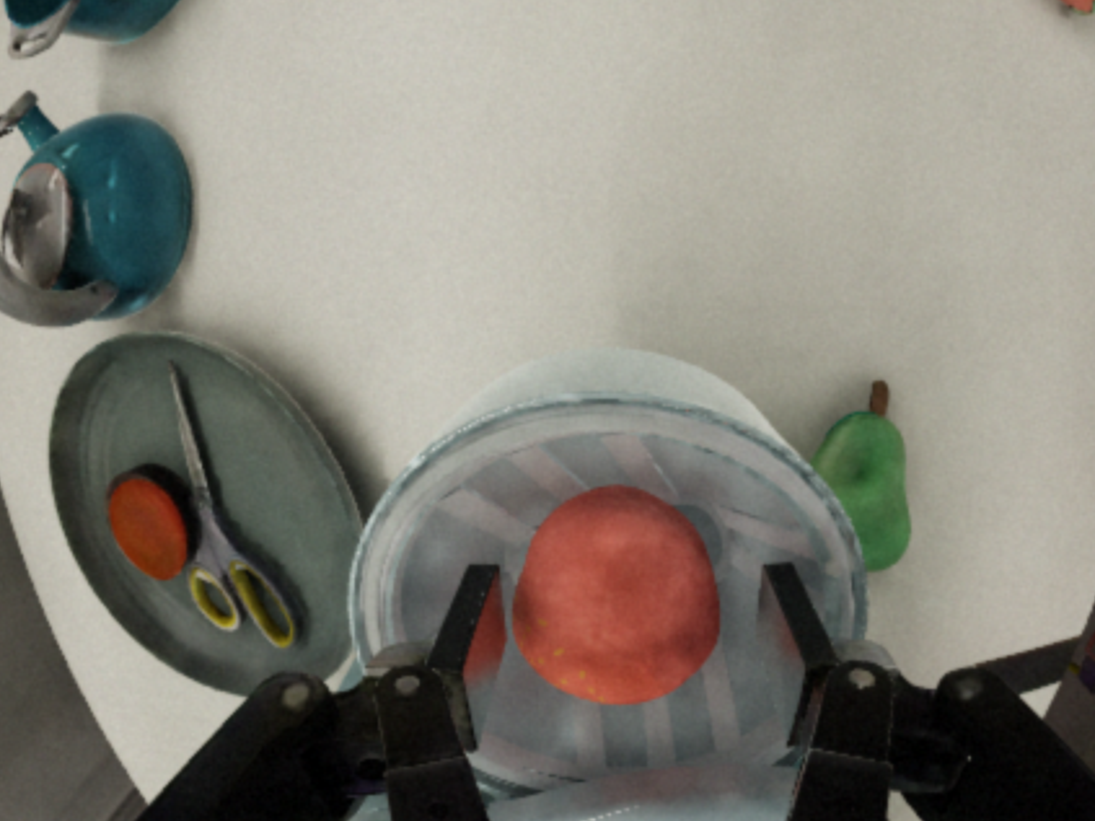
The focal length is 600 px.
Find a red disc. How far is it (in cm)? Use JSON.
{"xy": [169, 537], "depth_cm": 29.7}
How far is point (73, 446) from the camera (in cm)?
29.0
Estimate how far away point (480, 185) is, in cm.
27.4
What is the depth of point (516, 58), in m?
0.256
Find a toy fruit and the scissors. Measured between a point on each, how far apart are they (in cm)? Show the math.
Toy fruit: pixel (625, 555), depth ~ 11.7 cm
Scissors: pixel (223, 558), depth ~ 31.3 cm
Offset in the image plane ~ 25.4 cm
Depth offset = 31.3 - 11.7 = 19.6 cm
Straight-line distance = sqrt(offset in the image plane**2 + depth offset**2) = sqrt(25.4**2 + 19.6**2) = 32.1 cm
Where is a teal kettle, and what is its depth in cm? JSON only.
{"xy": [122, 275], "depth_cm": 24.2}
